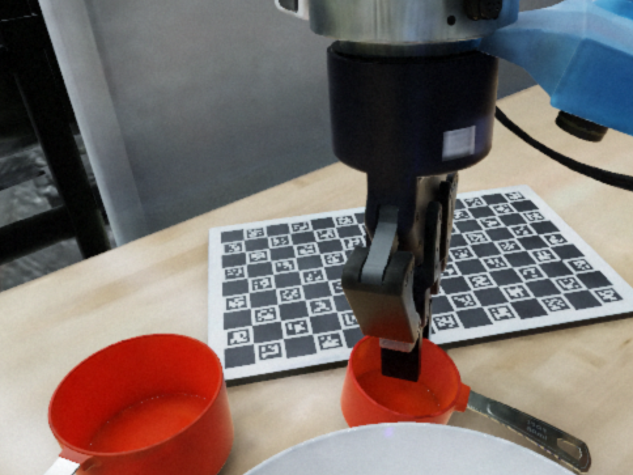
In this picture, how far from the camera is the red scooper @ x=109, y=418? In metres, please.
around 0.350 m
How far does the camera sit from the spot at x=542, y=58? In metres, please.
around 0.209 m
Pick the farther one: the spot at x=472, y=347 or the spot at x=560, y=223.
the spot at x=560, y=223
What's the camera's distance to the spot at x=349, y=236? In metres, please.
around 0.506 m
Along the viewing direction, how far away is the spot at x=532, y=229? In metres, please.
around 0.491 m
In this picture, how far from the camera is the spot at x=625, y=274? In metres, please.
around 0.437 m
Quick one: depth of the spot at x=322, y=279? In metres, please.
around 0.453 m
